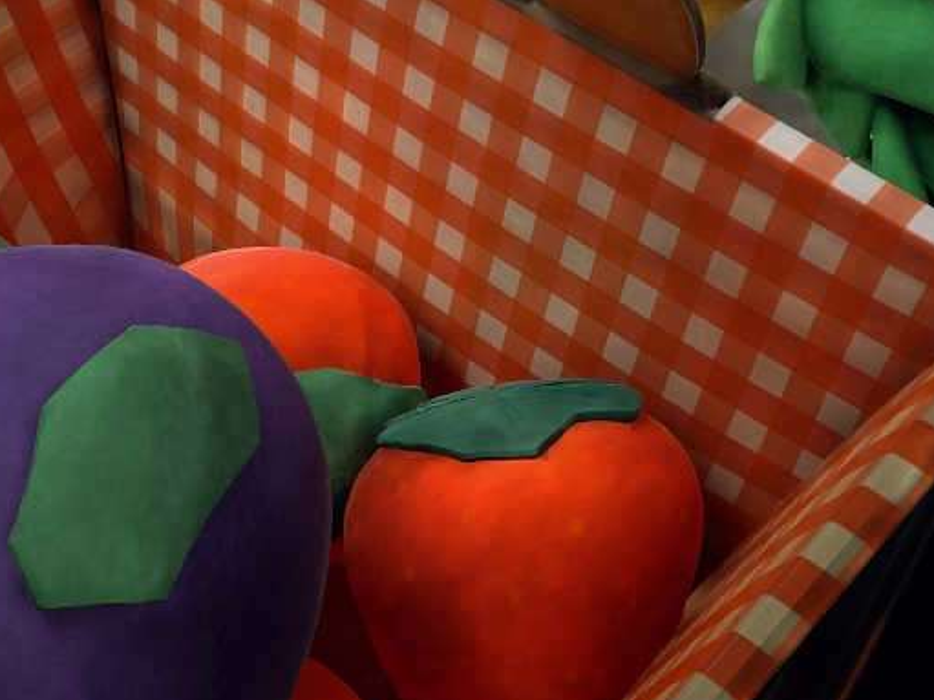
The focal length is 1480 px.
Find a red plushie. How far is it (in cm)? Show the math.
Pixel: (560, 569)
Edge pixels: (347, 567), (696, 567)
Size in pixels = 696 − 347 = 349 px
Real size ≈ 4.6 cm
Depth = focal length × real size / size in pixels = 1480 × 4.6 / 349 = 19.5 cm
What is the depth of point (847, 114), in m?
0.275
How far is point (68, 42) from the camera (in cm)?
24.9
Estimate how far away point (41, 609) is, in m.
0.133
